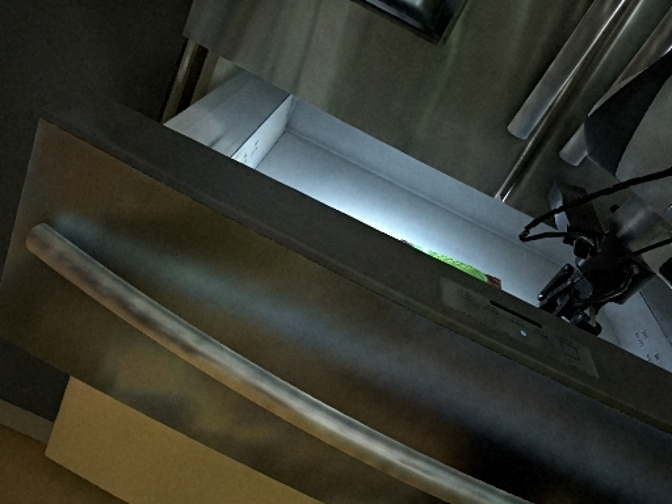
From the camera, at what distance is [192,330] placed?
507 millimetres

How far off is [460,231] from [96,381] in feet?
2.313

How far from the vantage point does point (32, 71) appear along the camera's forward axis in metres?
0.918

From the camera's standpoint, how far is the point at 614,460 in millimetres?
547

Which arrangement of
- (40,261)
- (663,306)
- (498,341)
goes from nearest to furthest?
(498,341), (40,261), (663,306)

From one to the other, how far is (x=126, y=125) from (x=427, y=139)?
38.1 cm

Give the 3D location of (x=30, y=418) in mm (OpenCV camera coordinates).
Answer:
(-583, 317, 1230)

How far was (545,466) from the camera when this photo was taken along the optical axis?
56.0 centimetres

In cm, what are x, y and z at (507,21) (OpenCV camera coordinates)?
(19.2, -25.8, 72.1)

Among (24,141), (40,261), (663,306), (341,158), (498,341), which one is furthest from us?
(341,158)

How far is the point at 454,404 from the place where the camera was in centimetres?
54.4

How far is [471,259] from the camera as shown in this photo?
105.1 centimetres

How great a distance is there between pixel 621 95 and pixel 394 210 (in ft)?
1.730

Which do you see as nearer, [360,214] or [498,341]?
[498,341]

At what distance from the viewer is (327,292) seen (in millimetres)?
518

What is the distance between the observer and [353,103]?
790mm

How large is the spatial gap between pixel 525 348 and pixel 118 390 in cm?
37.2

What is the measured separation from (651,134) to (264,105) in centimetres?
59.4

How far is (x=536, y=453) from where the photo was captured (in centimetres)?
55.5

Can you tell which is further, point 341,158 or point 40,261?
point 341,158

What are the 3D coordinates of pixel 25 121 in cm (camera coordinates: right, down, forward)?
(-45.9, -19.3, 95.1)

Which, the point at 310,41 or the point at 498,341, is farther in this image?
the point at 310,41

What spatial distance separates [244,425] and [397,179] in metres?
0.692
